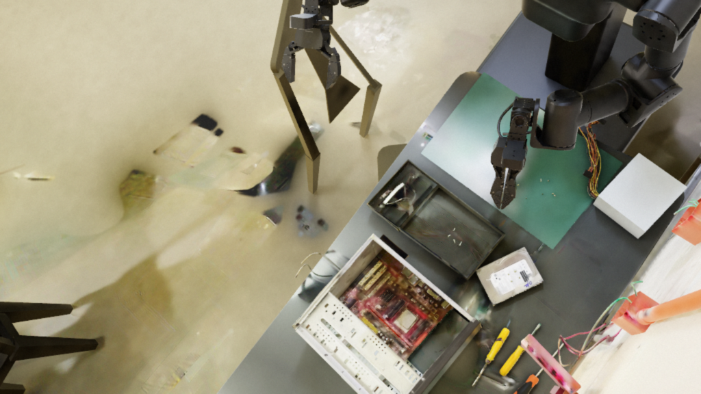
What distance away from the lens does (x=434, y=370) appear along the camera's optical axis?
4.213 ft

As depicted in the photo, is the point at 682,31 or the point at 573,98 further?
the point at 573,98

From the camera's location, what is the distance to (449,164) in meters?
1.59

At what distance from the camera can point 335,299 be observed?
4.588ft

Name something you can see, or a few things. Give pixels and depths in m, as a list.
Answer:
- yellow screwdriver (495,347): 1.412 m
- computer chassis (387,314): 1.488 m
- silver hard drive (501,282): 1.445 m
- black tray (414,204): 1.538 m

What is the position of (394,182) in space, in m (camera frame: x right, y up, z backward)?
(0.122, 0.041, -1.570)

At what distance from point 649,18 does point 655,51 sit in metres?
0.19

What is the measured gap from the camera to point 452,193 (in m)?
1.52

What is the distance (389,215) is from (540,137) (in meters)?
0.44

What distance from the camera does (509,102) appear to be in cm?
159.6

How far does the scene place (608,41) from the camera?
1.76m

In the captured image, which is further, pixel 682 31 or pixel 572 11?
pixel 572 11

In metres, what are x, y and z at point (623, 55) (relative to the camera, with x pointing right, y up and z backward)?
(0.943, 0.487, -1.956)

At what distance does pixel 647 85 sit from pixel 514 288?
57.6 cm

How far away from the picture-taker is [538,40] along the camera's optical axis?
2.05 meters

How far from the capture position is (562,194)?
149.1cm

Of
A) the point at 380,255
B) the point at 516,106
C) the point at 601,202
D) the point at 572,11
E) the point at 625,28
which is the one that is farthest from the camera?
the point at 625,28

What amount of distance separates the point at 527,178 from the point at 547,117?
0.908ft
